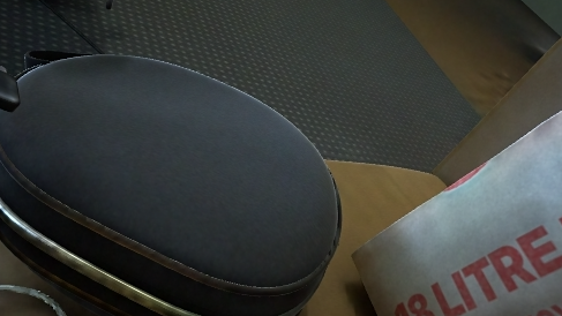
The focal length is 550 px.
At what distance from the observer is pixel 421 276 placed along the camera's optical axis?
39.1 cm

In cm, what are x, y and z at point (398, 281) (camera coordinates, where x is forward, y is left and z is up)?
(40.7, -8.5, -9.0)

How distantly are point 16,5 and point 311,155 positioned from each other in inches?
46.53

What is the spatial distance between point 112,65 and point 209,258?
196 millimetres

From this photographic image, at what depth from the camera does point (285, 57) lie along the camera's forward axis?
72.52 inches

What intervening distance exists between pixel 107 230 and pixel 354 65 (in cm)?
188.5

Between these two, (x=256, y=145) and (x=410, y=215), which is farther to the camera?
(x=410, y=215)

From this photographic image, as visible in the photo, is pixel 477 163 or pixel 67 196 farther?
pixel 477 163

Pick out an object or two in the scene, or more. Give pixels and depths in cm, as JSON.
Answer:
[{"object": "black oval case", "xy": [222, 198], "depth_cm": 30.7}]

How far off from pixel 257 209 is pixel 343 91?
1.595 meters

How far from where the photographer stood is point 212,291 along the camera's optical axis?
0.935 ft

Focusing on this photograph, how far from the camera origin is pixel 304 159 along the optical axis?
389 millimetres

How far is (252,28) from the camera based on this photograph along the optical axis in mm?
1871

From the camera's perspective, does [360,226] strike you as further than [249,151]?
Yes

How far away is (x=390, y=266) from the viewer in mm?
417

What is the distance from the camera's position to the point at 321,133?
1605mm

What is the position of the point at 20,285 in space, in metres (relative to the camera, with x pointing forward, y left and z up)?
(0.342, 0.163, -0.080)

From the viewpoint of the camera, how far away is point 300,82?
1.766 meters
